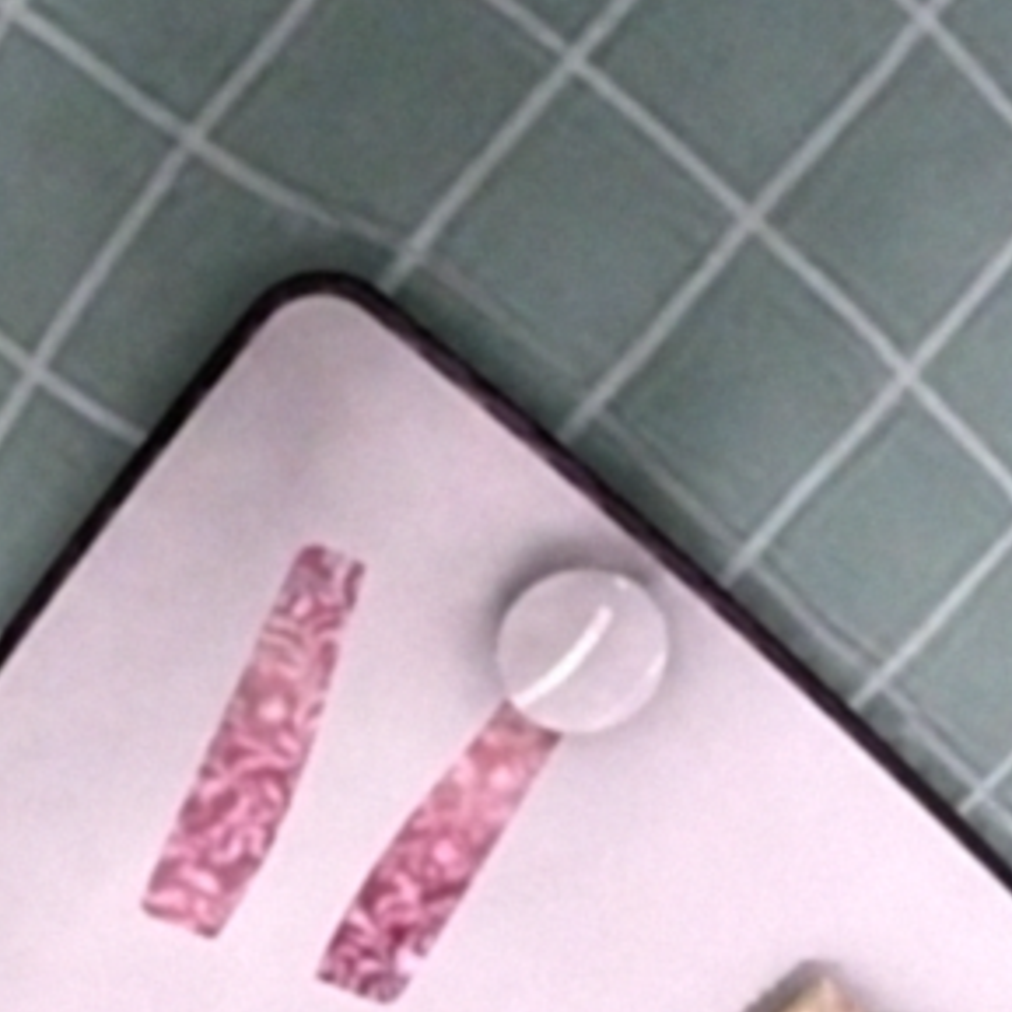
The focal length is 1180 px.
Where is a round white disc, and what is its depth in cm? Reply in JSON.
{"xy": [604, 635], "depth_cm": 18.9}
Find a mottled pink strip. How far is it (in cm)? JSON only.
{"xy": [316, 625], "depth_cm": 20.2}
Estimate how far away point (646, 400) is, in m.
0.192
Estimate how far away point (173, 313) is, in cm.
18.8
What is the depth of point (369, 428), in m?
0.188
